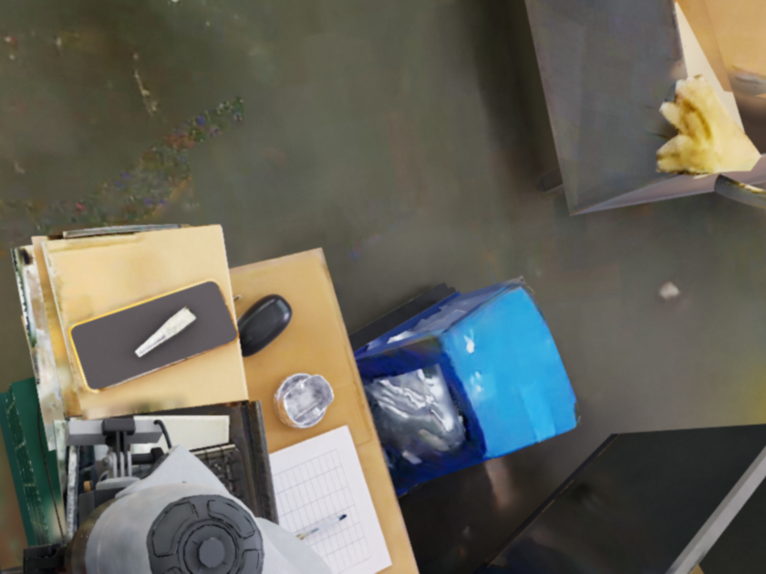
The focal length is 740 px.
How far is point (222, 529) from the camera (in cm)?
44.0
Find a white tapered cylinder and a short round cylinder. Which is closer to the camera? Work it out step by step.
White tapered cylinder: at (170, 327), depth ~ 81.5 cm
Short round cylinder: at (304, 392), depth ~ 108.3 cm
Comparison: 81.5 < 108.3
Closer: white tapered cylinder
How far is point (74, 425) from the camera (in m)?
0.62
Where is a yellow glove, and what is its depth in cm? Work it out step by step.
Position in the image: (723, 148)
Opposite edges: (708, 83), (708, 174)
Size in the image = 174 - 83 = 91 px
Physical size ~ 18.3 cm
Depth = focal length * physical size / size in the image = 740 * 18.3 / 91 = 148.8 cm
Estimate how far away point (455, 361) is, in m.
1.35
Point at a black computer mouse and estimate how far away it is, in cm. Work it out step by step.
Position in the image: (260, 333)
Opposite edges: (246, 310), (275, 339)
Size in the image = sqrt((275 - 246)**2 + (339 - 310)**2) = 41 px
Physical size ~ 5.9 cm
Depth = focal length * physical size / size in the image = 740 * 5.9 / 41 = 106.5 cm
